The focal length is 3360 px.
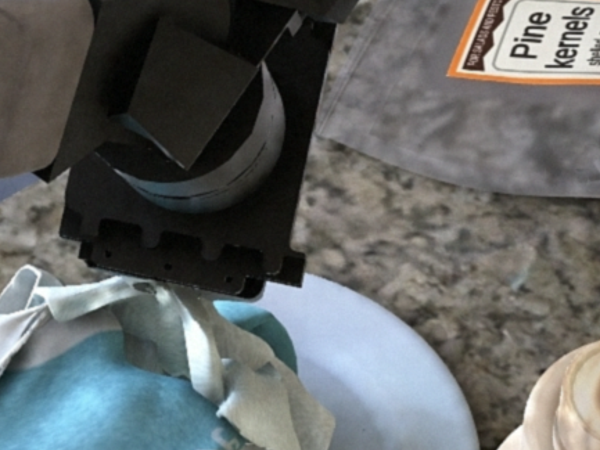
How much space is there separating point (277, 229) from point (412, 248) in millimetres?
237

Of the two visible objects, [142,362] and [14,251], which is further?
[14,251]

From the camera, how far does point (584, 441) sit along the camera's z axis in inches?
36.02

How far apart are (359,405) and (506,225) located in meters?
0.11

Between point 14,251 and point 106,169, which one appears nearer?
point 106,169

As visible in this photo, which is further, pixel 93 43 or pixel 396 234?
pixel 396 234

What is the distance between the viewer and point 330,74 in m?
1.37

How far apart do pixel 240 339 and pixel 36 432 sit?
96mm

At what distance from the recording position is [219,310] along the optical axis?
3.947 feet

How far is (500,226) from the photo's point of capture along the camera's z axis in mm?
1315

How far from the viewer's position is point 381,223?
4.311 feet

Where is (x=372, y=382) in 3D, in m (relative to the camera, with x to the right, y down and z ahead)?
(0.027, 0.059, 1.250)

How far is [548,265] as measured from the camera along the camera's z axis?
1.30 metres

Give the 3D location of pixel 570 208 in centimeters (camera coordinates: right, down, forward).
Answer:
(10.6, -0.7, 132.2)

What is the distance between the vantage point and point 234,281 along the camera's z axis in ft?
3.54

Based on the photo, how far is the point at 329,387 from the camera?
1.25m

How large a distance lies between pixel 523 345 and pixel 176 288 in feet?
0.68
